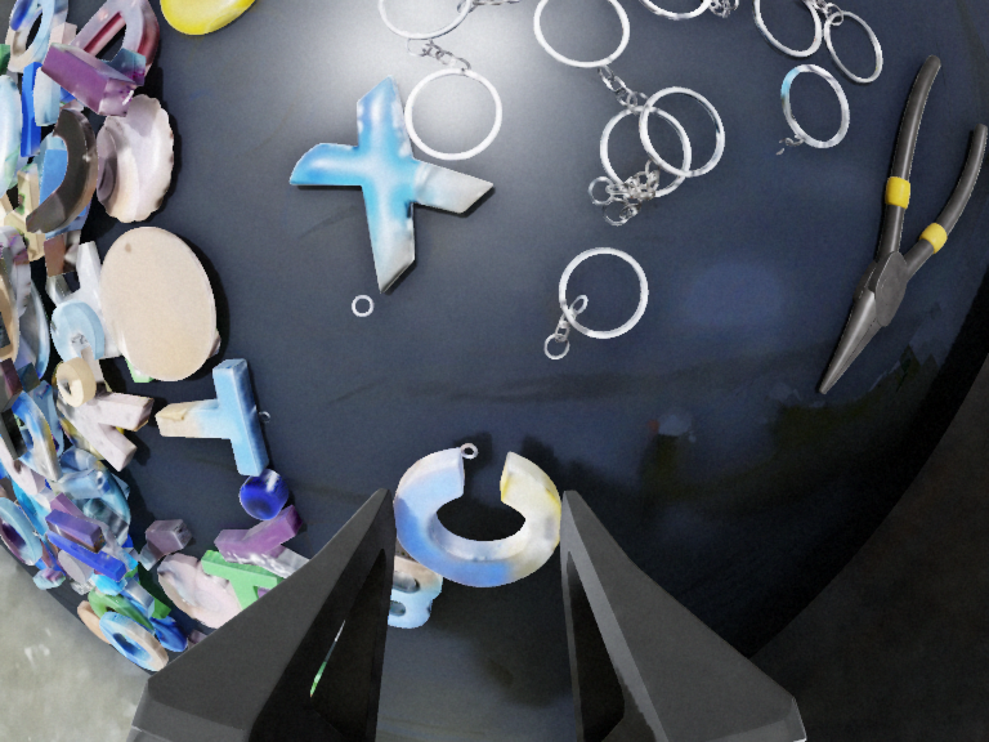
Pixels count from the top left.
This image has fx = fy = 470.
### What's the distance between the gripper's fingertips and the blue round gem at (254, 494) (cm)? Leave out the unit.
9.3

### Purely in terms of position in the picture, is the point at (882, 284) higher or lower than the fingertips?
higher

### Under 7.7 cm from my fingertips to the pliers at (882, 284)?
no

